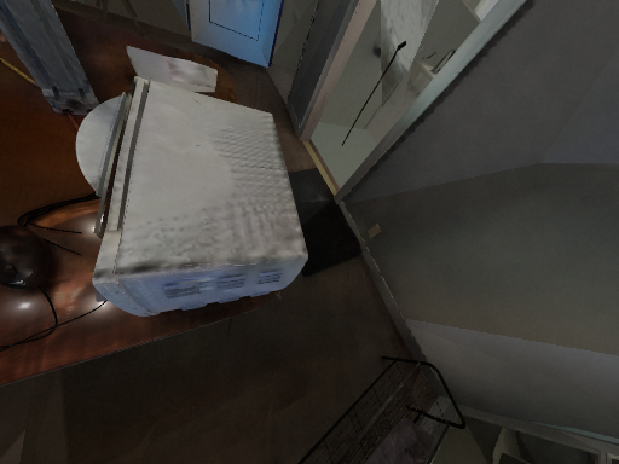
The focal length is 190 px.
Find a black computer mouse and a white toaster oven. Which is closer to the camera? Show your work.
Black computer mouse: pixel (22, 260), depth ≈ 26.8 cm
White toaster oven: pixel (169, 209), depth ≈ 22.6 cm
Compare the depths: 22.6 < 26.8
Closer: white toaster oven
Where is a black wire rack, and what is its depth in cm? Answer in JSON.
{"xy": [401, 444], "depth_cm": 79.1}
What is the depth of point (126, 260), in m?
0.18
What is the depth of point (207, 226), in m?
0.23
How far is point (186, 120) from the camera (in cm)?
30.4
